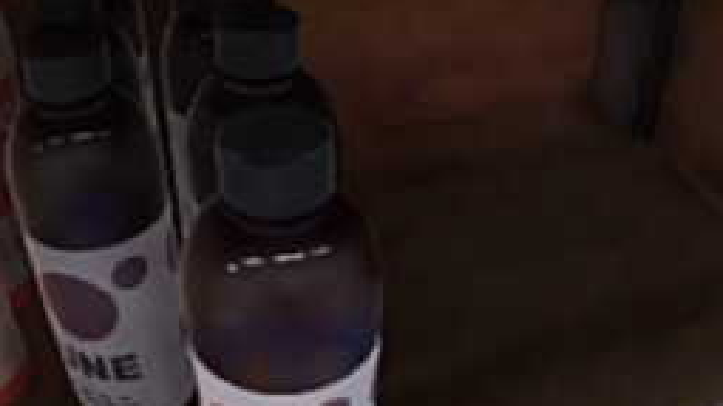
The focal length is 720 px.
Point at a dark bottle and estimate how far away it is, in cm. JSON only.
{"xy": [284, 347], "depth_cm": 19.6}
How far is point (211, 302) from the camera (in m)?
0.199
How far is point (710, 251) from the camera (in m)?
0.432
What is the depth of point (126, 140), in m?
0.262
